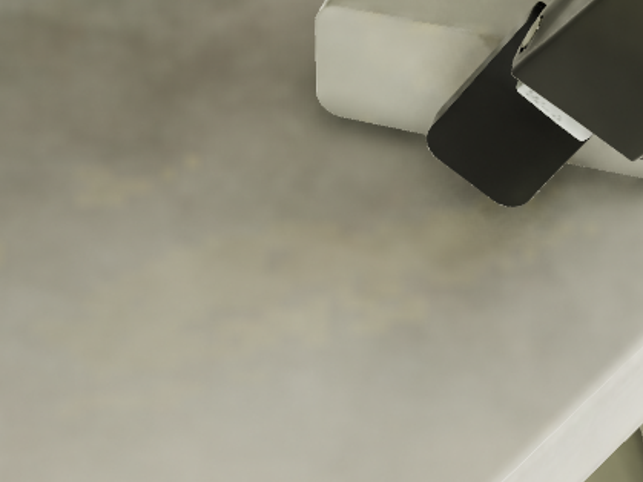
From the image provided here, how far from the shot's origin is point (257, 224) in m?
0.527

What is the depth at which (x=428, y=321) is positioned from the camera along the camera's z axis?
50.7 centimetres

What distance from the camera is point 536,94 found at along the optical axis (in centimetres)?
48.7

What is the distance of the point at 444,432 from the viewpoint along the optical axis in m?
0.488

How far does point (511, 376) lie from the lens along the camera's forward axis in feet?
1.631

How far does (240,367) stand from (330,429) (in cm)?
2.1

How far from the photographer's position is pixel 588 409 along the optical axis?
49.3cm

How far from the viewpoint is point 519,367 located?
1.636ft

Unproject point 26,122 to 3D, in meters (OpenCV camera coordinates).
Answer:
(-0.054, -0.022, 0.549)

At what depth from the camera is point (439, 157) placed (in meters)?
0.519

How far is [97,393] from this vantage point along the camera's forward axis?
0.496 metres

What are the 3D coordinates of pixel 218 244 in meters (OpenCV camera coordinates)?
(-0.018, 0.001, 0.523)

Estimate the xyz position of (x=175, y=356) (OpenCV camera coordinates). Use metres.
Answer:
(-0.024, 0.019, 0.502)
